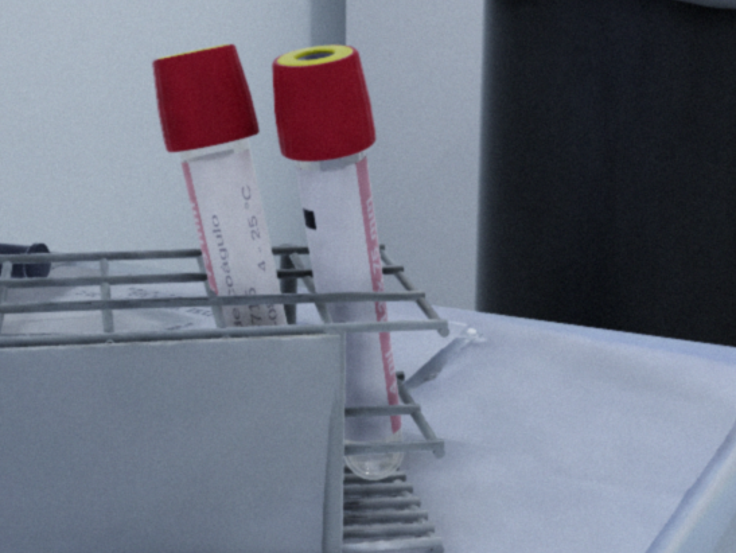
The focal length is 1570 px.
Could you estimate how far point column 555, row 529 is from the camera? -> 281 millimetres
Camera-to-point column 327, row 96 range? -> 260 millimetres
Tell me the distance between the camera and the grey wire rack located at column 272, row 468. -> 256 millimetres
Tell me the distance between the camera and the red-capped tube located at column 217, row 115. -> 268 millimetres
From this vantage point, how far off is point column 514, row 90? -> 641 millimetres
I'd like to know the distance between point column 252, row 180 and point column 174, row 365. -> 42 millimetres
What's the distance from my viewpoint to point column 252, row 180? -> 275 millimetres
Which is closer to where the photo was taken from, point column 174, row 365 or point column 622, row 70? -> point column 174, row 365
